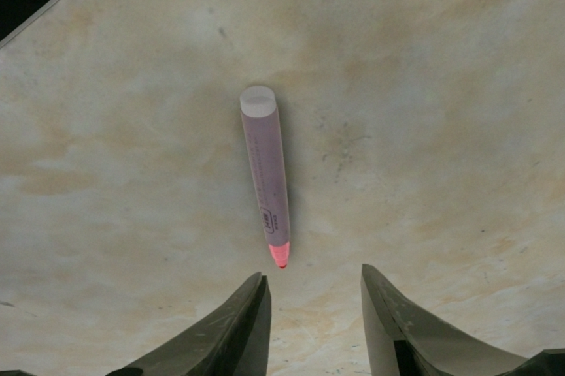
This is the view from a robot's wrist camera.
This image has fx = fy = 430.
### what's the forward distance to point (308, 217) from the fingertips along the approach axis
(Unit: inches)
1.9 in forward.

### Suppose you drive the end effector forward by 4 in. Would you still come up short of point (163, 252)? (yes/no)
no

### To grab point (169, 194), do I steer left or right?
Going by the photo, left.

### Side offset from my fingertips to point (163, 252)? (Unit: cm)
Just about 7.1 cm left.

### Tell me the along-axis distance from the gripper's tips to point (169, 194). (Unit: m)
Estimated 0.043 m.

